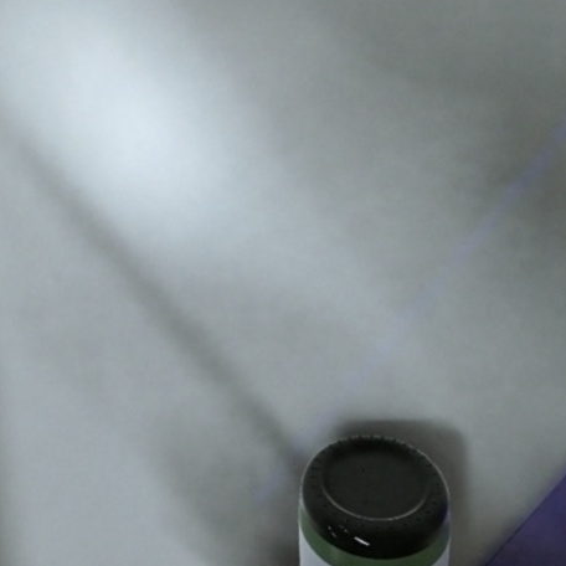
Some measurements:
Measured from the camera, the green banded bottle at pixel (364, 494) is 0.066 meters away.
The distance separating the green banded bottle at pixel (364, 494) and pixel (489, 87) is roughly 0.068 meters.
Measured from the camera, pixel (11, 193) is 0.075 meters away.
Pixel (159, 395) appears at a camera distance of 0.085 meters.
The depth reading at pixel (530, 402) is 0.081 meters.
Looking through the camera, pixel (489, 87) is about 0.066 meters away.
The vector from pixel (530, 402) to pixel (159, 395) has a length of 0.073 meters.
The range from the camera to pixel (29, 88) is 0.070 meters.
